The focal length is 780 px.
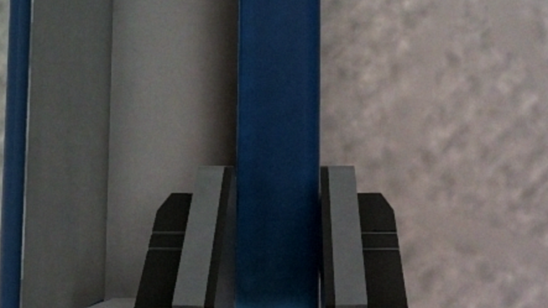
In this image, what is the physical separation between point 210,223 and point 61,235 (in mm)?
25

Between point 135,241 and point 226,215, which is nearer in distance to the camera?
point 226,215

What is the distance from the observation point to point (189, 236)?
135 mm

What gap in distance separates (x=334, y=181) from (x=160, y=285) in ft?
0.12

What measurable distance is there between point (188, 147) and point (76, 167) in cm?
4.2

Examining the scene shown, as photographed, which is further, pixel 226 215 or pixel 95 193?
pixel 95 193

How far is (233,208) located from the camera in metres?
0.15

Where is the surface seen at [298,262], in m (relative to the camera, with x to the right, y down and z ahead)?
(0.005, 0.022, 0.156)

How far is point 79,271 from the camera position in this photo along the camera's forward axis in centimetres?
15.8

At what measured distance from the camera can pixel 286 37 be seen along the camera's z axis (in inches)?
6.32

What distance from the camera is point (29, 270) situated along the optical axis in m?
0.11

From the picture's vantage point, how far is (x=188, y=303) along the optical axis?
123 mm

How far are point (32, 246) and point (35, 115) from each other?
1.8cm

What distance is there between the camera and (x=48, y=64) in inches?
4.69

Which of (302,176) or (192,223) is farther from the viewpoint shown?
(302,176)

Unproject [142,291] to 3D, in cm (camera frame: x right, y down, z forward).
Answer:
(-2.2, 2.3, 13.1)

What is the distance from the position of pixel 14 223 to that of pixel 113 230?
0.284 ft

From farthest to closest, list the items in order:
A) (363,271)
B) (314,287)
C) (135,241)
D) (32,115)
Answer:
(135,241) > (314,287) > (363,271) > (32,115)

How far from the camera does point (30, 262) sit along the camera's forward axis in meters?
0.11

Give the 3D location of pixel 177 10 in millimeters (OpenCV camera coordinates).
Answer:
(-23, -35, 193)

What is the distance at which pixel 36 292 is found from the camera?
11.3 centimetres

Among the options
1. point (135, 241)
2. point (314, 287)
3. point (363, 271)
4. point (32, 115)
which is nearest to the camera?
point (32, 115)

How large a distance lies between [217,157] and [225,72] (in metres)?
0.02
